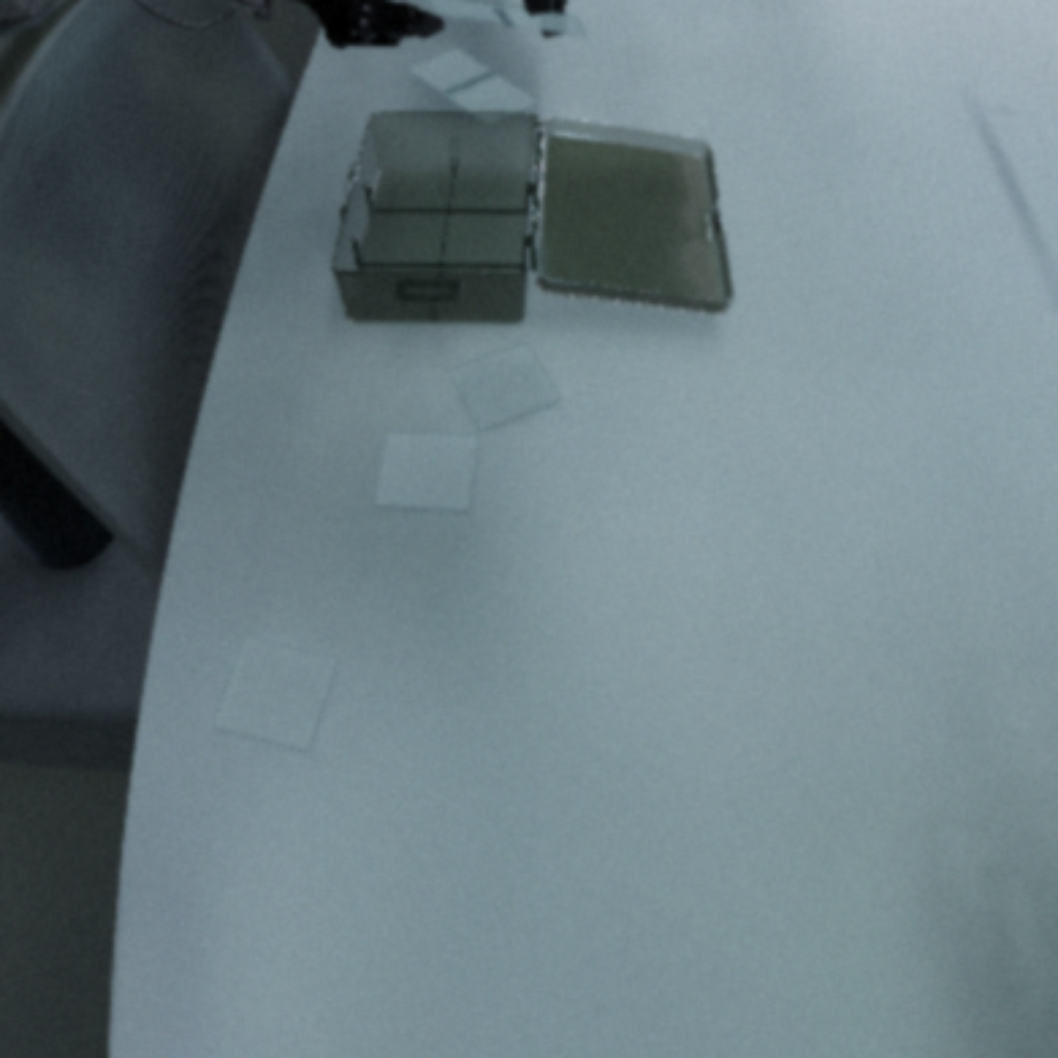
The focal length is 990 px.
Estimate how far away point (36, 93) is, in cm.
45.9
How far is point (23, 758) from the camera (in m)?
1.002
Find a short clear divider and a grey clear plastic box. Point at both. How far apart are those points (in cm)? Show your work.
Short clear divider: at (497, 378), depth ≈ 56.0 cm
Grey clear plastic box: at (440, 223), depth ≈ 62.4 cm
Offset in the image plane ≈ 12.6 cm
Depth offset = 62.4 − 56.0 = 6.4 cm
Total distance = √(offset in the image plane² + depth offset²) = √(12.6² + 6.4²) = 14.1 cm
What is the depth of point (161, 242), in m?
0.579
